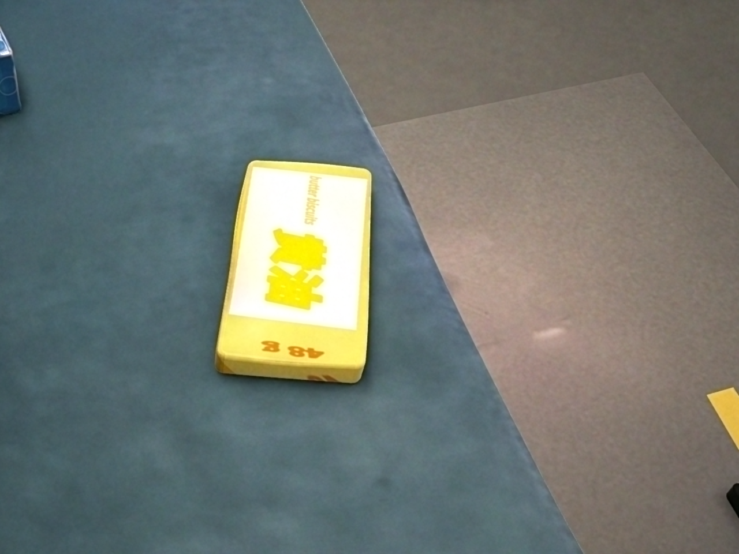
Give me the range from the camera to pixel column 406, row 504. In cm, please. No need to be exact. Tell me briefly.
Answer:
53 centimetres or so.
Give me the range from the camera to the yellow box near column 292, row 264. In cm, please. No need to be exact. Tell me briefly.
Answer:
59 centimetres or so.
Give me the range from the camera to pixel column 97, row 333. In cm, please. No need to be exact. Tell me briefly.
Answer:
57 centimetres or so.
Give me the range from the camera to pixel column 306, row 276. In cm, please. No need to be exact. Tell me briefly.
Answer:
59 centimetres or so.
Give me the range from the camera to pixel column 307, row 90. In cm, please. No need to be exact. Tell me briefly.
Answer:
71 centimetres or so.
